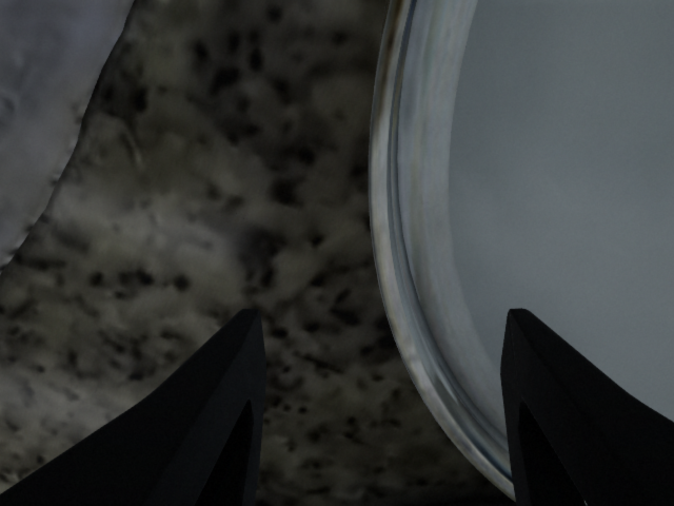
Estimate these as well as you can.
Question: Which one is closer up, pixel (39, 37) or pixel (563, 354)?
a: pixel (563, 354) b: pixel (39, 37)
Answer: a

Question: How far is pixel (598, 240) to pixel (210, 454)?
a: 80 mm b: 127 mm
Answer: b

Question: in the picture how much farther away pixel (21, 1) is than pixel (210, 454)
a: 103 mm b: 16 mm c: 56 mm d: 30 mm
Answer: a

